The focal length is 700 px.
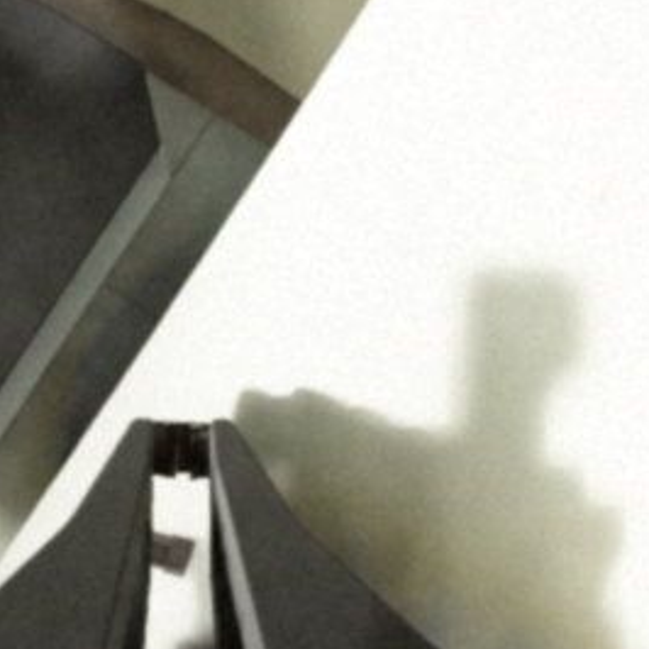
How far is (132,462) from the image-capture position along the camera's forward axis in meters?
0.09

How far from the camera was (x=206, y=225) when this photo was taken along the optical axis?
881 mm

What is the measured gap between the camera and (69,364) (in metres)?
0.86

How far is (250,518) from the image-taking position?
0.08 meters

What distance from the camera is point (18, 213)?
0.61m

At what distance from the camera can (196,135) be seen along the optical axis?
2.868 ft

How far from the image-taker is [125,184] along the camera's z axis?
0.63m

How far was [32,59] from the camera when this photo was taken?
0.61 m

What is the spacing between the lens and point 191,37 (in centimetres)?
55.3

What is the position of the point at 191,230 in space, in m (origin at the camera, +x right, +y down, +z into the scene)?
(-0.169, -0.120, 0.878)
